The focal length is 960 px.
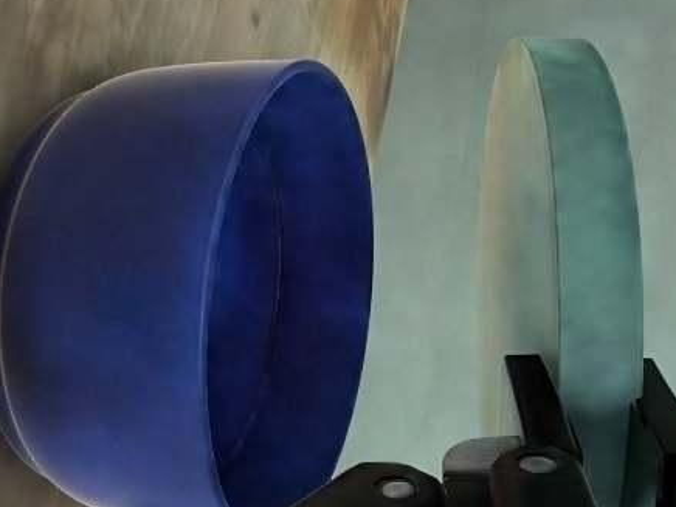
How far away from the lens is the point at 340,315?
0.872ft

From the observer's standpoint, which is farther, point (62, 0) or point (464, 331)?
point (464, 331)

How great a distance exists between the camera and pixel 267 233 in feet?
0.878

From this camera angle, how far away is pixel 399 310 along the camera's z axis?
1.389ft

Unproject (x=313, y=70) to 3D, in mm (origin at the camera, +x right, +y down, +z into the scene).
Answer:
(-5, -39, 208)

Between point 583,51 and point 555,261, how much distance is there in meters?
0.047

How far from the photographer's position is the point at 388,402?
409 millimetres

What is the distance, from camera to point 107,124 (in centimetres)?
18.6

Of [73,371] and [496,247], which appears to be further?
[496,247]

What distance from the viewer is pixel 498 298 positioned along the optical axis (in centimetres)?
21.3

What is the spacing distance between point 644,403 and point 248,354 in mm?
143

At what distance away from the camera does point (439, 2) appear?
481mm

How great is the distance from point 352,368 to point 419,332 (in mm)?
161

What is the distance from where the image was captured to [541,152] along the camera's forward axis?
6.29 inches

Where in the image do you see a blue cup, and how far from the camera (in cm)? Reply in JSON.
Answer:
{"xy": [213, 374], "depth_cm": 26.7}

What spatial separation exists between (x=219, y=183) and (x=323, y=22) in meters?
0.210

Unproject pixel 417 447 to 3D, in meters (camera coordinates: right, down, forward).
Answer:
(0.034, 0.081, 0.401)

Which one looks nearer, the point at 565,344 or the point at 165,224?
the point at 565,344
